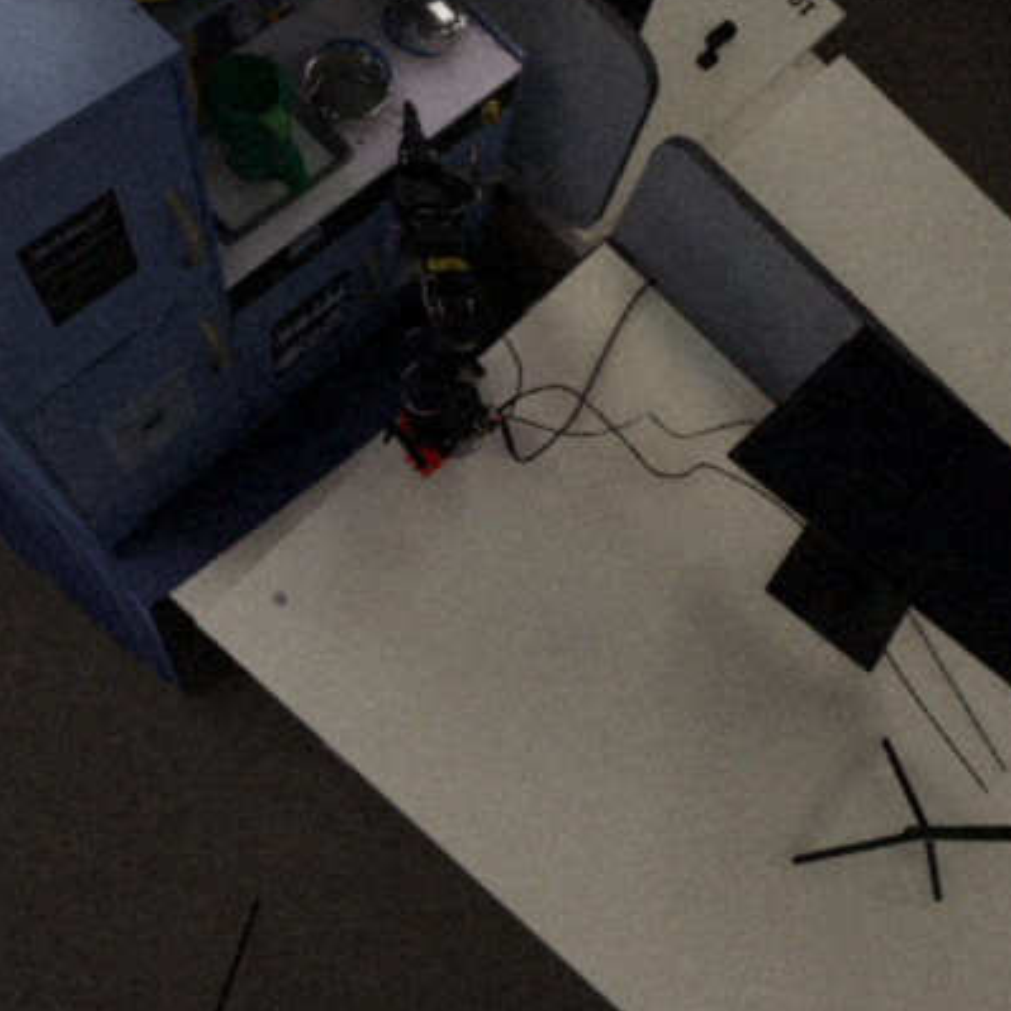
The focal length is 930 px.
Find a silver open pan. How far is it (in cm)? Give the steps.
Position in the image: (358, 82)
Edge pixels: (307, 88), (389, 88)
Span in the image = 389 - 307 = 82 px
Actual span ≈ 10.3 cm
Distance = focal length * actual span / span in the image = 930 * 10.3 / 82 = 116.8 cm
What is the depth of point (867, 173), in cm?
198.5
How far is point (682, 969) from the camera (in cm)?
117.7
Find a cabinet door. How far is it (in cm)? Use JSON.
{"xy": [46, 216], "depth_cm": 76.2}
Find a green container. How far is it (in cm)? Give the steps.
Position in the image: (234, 148)
Edge pixels: (215, 145), (306, 167)
Span in the image = sqrt((306 - 215)^2 + (167 - 145)^2) = 94 px
Actual span ≈ 10.5 cm
Distance = focal length * actual span / span in the image = 930 * 10.5 / 94 = 103.9 cm
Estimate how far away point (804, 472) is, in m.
1.145
